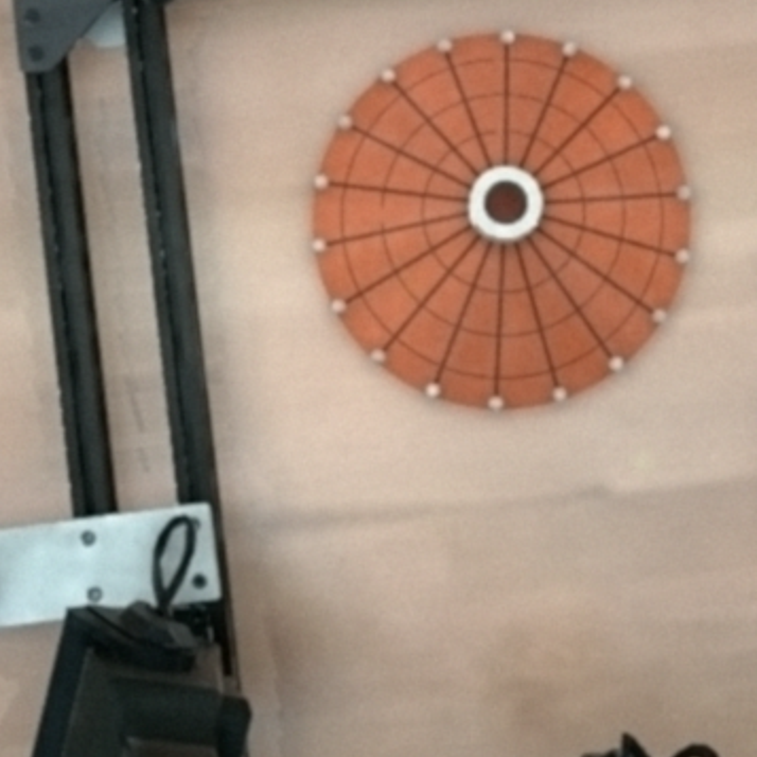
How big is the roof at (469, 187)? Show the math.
True size ~ 20.5 cm
Opposite edges: (368, 86), (635, 353)
Apparent size = sqrt((635 - 368)**2 + (353 - 86)**2) = 378 px
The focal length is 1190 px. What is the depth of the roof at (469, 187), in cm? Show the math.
Distance = focal length * true size / apparent size = 1190 * 20.5 / 378 = 64.5 cm
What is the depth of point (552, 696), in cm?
64.3
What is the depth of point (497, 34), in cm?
65.2
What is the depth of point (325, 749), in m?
0.643
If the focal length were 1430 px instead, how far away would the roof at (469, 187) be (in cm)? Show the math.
Distance = focal length * true size / apparent size = 1430 * 20.5 / 378 = 77.6 cm
